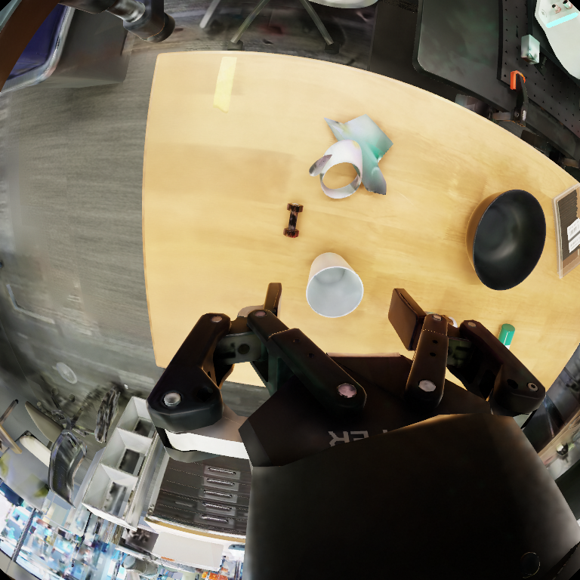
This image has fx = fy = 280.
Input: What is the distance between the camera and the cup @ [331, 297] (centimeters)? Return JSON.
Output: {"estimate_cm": 41.4}
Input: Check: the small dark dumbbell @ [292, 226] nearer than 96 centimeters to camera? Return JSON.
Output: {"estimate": true}
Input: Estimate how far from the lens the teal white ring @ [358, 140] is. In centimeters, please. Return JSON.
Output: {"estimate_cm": 32.6}
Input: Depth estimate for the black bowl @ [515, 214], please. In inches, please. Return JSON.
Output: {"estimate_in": 14.3}
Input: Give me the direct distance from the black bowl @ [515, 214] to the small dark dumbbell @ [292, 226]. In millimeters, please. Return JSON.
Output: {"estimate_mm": 397}
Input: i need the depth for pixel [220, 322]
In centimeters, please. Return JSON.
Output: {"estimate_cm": 11.1}
